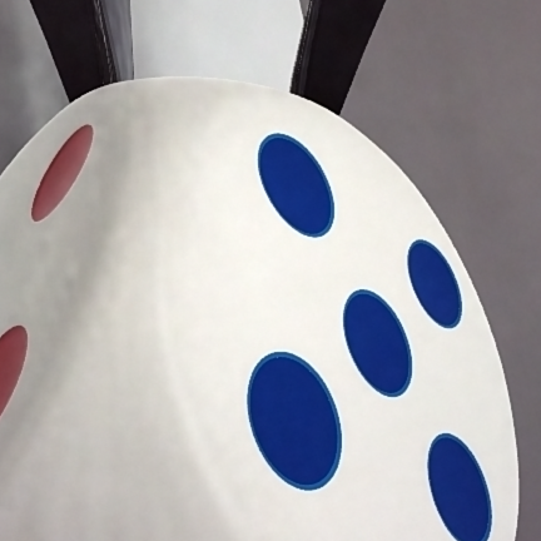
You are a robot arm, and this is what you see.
Pixel [382, 165] is farther from the camera than pixel [97, 426] by 0.050 metres.
Compared with pixel [241, 438], pixel [199, 58] is farther from the lens by 0.179 metres.
Going straight from pixel [170, 123] to pixel [97, 426] covers 0.038 metres.
Of pixel [202, 357] and pixel [461, 516], the one nearer the lens is pixel [202, 357].
Taking depth into account, pixel [382, 165] and pixel [202, 357] are 0.058 metres apart.
Pixel [170, 123] is at a depth of 0.085 metres.
